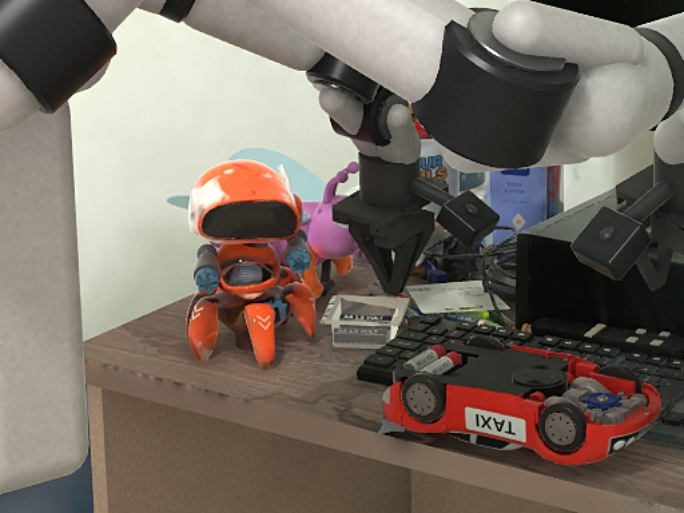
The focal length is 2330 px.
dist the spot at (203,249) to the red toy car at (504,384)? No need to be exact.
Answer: 0.4 meters.
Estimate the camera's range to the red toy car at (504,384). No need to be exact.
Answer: 1.9 meters.
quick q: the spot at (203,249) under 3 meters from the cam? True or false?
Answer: True.
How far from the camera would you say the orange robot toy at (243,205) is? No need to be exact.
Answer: 2.1 meters.
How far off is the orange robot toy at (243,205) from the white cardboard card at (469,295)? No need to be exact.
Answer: 0.3 meters.
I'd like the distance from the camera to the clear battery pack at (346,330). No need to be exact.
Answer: 2.1 meters.
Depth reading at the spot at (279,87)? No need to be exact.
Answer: 2.5 meters.
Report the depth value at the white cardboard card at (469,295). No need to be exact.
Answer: 2.2 meters.
